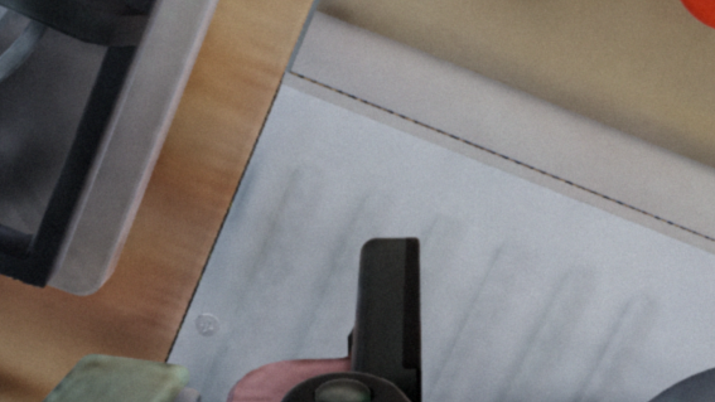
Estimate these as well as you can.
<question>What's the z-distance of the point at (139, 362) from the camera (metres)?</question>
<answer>roughly 0.119 m</answer>
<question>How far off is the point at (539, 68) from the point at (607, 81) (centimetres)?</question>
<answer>roughly 2.2 cm</answer>
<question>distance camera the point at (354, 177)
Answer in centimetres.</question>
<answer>roughly 33.7 cm</answer>
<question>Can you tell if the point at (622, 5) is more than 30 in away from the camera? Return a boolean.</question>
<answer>false</answer>
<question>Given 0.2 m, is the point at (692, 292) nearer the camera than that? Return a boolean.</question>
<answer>false</answer>
